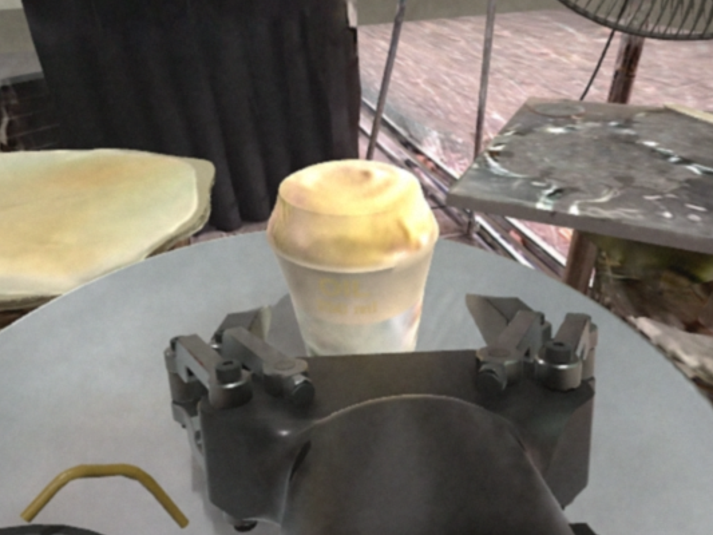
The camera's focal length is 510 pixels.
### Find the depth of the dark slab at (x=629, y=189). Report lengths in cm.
Approx. 45.0 centimetres

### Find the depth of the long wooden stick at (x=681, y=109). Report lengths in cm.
Approx. 61.9 centimetres

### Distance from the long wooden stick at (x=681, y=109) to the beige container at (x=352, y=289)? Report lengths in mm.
Approx. 599 millimetres

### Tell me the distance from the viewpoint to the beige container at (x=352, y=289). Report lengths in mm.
Approx. 210 millimetres

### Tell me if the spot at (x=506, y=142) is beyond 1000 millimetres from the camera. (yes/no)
No

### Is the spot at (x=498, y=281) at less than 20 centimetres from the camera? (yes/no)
No

